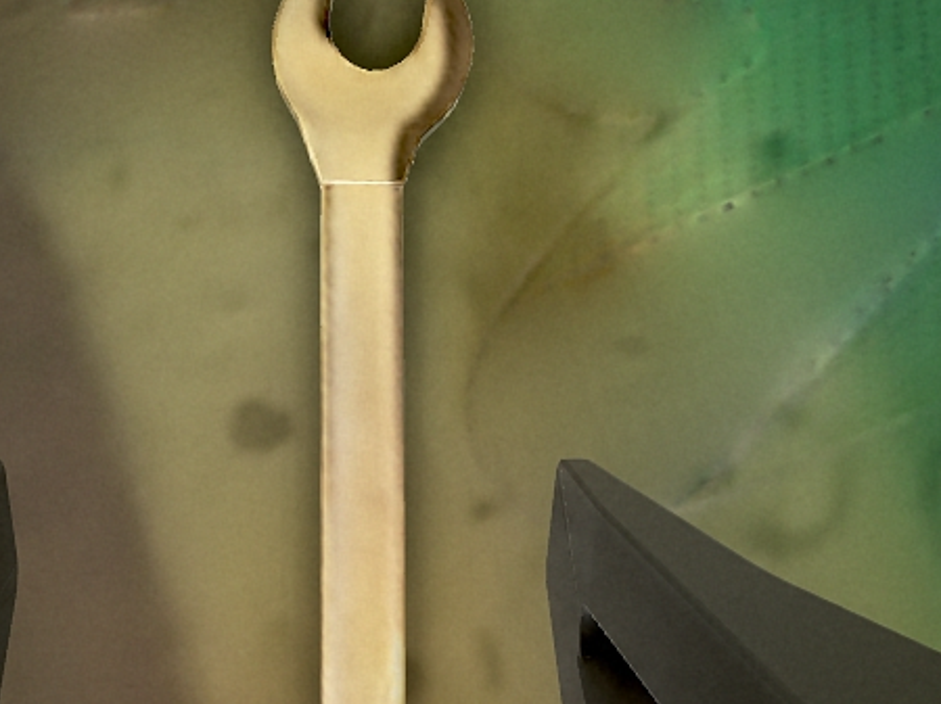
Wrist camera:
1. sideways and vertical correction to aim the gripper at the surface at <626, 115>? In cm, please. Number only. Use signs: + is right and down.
+5.5, -0.1
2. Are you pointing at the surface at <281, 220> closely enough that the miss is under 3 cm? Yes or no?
Yes.
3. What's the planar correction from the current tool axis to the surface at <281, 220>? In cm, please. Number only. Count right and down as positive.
-0.2, +1.3
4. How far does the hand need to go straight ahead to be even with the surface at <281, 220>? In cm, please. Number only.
9.7
